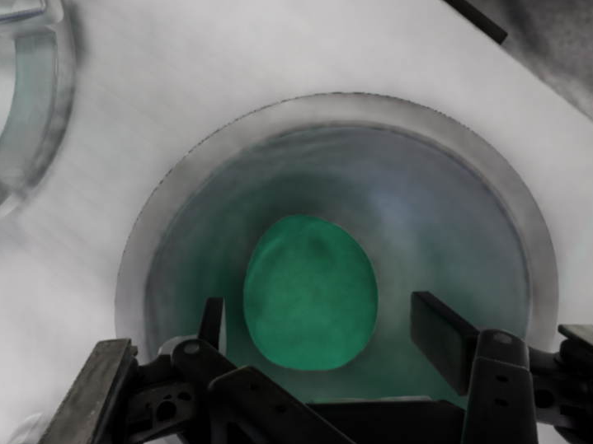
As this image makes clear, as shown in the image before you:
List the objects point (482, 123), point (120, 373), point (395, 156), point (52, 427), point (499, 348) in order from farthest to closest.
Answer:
point (395, 156)
point (482, 123)
point (499, 348)
point (120, 373)
point (52, 427)

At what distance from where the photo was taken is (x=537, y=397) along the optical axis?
0.119 m

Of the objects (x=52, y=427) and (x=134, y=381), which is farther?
(x=134, y=381)

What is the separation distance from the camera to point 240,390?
0.087 m

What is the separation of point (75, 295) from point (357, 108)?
123 mm

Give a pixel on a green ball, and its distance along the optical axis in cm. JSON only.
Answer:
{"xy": [320, 285], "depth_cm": 15.0}

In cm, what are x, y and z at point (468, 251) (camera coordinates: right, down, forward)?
(7.3, 1.2, 17.8)

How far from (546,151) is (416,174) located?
0.144ft

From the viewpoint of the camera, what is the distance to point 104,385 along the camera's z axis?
86mm

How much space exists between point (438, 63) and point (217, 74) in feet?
0.250

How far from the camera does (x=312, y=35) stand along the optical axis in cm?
12.7

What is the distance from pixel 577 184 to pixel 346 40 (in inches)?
3.91

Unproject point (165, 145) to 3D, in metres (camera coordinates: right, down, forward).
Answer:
(-0.047, -0.027, 0.128)

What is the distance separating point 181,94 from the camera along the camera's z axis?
0.409ft

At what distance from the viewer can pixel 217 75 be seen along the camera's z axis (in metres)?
0.125

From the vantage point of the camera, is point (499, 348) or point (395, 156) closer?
point (499, 348)

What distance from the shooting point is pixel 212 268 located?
18.6cm

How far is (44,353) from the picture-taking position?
0.452 ft
